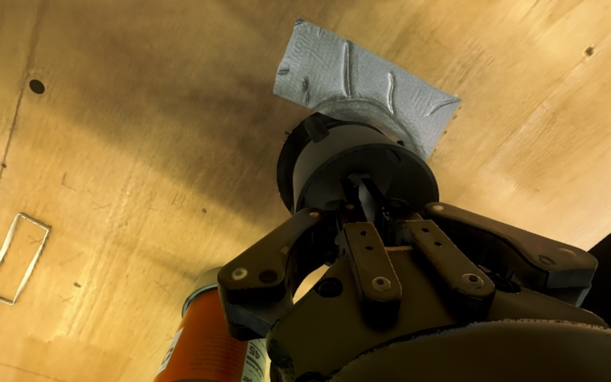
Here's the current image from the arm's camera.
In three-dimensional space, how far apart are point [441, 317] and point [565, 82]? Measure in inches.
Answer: 8.4
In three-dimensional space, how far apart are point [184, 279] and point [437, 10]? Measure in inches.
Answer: 11.2
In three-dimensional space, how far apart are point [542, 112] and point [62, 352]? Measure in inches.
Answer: 19.1
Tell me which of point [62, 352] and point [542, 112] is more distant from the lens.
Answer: point [62, 352]
